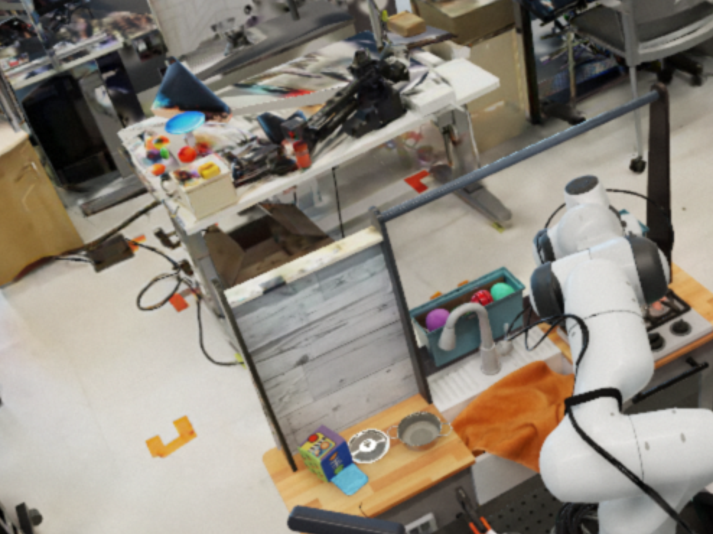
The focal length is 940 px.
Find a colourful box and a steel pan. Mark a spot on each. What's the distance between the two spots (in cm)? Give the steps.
Colourful box: pixel (329, 462), depth ≈ 198.3 cm
Steel pan: pixel (416, 432), depth ≈ 208.1 cm
Gap across the image ≈ 19.0 cm
Depth gap = 208.1 - 198.3 = 9.8 cm
Total distance = √(gap across the image² + depth gap²) = √(19.0² + 9.8²) = 21.4 cm
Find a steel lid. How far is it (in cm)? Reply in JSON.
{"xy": [375, 443], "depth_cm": 207.2}
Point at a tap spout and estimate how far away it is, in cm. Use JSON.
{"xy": [448, 344], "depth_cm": 205.9}
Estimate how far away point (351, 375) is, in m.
2.046
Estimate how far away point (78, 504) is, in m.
2.863
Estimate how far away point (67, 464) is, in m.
2.995
